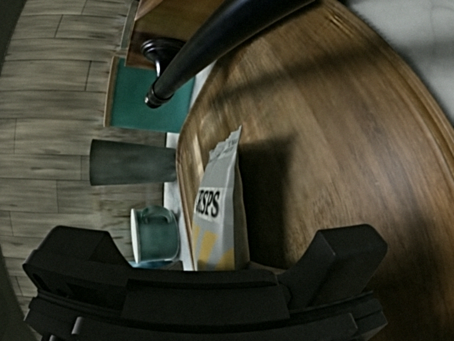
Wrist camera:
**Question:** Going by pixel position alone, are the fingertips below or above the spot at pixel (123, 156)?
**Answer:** below

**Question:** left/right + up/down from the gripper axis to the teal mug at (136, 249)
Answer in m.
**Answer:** left by 0.144 m / down by 0.150 m

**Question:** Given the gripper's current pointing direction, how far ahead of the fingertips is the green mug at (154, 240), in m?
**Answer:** 0.175 m

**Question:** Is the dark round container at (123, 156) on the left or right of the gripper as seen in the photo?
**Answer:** left

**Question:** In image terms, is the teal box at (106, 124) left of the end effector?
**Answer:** yes

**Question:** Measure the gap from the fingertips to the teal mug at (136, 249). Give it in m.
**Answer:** 0.261 m

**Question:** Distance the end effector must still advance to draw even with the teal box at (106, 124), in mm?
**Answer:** 214 mm

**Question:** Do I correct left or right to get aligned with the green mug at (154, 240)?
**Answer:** left

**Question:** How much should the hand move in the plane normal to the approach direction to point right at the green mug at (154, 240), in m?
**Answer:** left by 0.110 m / down by 0.142 m

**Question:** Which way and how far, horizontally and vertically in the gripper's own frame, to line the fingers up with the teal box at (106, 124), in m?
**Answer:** left by 0.173 m / up by 0.064 m

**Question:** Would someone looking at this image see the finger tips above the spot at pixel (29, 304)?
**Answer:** yes

